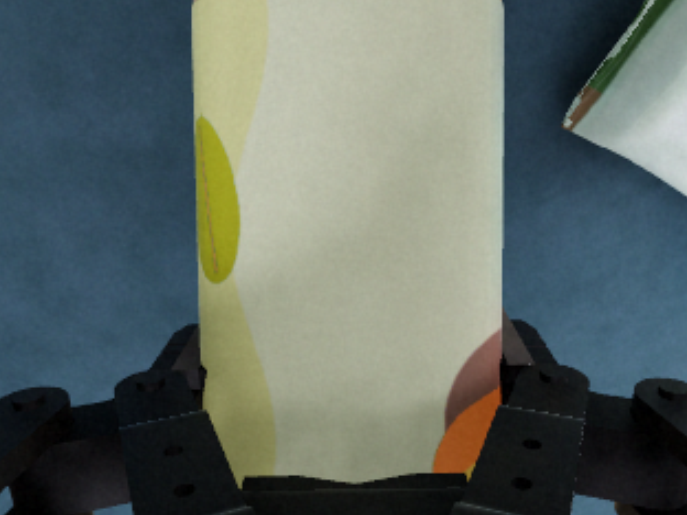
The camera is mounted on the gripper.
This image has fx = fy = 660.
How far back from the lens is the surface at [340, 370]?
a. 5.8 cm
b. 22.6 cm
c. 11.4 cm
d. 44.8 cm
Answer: c
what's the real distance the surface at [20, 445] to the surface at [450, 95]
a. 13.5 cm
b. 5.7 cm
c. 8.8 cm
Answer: c
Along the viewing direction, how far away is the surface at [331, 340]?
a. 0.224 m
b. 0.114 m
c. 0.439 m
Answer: b
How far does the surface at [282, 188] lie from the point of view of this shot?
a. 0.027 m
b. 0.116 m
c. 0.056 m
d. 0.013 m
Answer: b
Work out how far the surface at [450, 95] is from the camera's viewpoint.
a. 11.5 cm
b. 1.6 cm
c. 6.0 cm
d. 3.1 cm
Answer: a
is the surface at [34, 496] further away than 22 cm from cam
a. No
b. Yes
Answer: a
